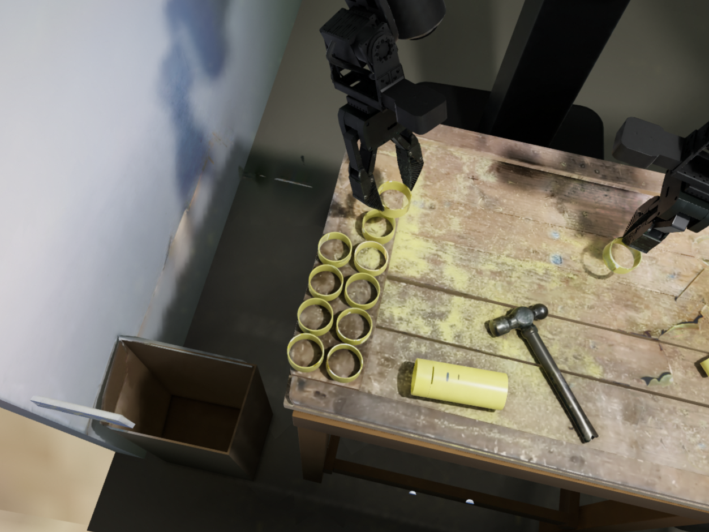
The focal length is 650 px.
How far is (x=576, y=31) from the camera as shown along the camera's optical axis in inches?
49.72

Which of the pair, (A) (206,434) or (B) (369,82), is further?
(A) (206,434)

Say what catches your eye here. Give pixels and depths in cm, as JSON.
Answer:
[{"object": "open carton", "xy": [197, 429], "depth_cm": 176.2}, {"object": "yellow hollow cylinder", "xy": [419, 377], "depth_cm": 88.6}, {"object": "ball peen hammer", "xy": [510, 321], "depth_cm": 95.5}, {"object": "yellow plastic pipe", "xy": [446, 385], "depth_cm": 88.6}, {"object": "yellow ring", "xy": [389, 185], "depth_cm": 97.1}]

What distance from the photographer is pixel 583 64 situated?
4.388 feet

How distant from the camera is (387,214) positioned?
956 mm

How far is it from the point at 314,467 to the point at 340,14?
1020mm

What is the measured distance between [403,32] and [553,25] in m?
0.581

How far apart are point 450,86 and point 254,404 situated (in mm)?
1067

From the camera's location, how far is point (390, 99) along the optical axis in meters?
0.772

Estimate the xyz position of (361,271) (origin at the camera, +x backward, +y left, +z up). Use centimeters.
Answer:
(-98.3, -1.1, -0.8)

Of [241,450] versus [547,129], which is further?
[547,129]

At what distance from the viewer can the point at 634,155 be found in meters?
0.775

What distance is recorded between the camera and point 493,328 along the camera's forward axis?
0.954 m

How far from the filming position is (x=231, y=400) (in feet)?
5.618

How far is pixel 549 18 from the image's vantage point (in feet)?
4.088

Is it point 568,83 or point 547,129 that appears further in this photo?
point 547,129

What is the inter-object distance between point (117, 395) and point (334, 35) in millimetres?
928

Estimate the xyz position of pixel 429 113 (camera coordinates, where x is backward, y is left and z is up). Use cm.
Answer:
(-74.1, -8.5, 17.3)
